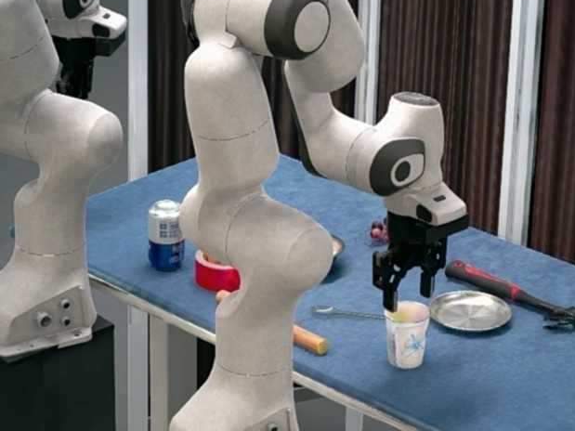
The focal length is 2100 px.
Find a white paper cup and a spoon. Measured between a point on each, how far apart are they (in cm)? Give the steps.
White paper cup: pixel (409, 333), depth: about 323.8 cm
Spoon: pixel (322, 310), depth: about 343.6 cm
Difference in the image plane: about 13.9 cm
Depth difference = 343.6 - 323.8 = 19.8 cm
Total distance = sqrt(difference in the image plane^2 + depth difference^2) = sqrt(13.9^2 + 19.8^2) = 24.2 cm
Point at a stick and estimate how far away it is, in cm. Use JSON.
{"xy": [308, 338], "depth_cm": 330.6}
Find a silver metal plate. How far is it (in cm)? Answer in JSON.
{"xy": [456, 307], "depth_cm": 346.3}
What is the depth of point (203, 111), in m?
2.745
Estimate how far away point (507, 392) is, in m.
3.211
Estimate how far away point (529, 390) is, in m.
3.218
